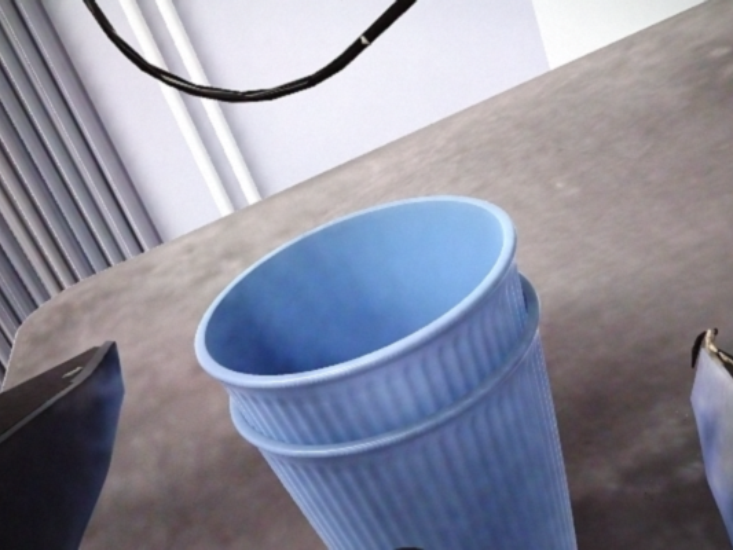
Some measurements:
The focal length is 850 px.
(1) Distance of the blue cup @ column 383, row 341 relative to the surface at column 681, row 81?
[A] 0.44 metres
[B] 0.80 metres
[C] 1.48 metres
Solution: A
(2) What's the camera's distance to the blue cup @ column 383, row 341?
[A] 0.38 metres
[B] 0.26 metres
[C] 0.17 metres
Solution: B
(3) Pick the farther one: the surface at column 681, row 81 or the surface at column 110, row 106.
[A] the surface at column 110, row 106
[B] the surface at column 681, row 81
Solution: A
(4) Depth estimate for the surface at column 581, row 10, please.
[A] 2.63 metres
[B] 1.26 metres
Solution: B
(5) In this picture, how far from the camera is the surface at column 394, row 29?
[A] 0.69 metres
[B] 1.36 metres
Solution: B
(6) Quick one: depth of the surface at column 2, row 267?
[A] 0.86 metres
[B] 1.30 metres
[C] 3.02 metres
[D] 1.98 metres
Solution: B
